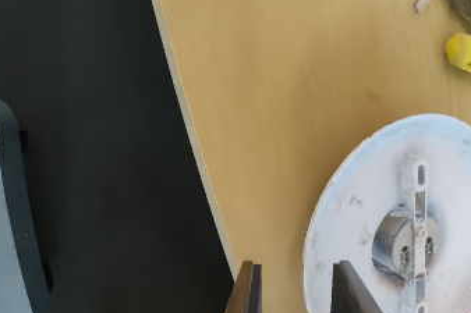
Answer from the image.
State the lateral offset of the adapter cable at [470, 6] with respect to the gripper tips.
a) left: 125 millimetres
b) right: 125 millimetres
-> b)
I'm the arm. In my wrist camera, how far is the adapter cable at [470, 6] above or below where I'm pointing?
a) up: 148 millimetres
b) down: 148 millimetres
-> a)
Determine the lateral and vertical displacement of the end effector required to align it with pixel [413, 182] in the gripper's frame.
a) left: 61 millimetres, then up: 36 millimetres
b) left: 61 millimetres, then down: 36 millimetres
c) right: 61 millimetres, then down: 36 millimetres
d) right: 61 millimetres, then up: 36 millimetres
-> d)
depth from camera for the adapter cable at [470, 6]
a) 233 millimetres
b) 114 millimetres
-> a)
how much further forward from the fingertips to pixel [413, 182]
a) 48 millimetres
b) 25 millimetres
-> a)
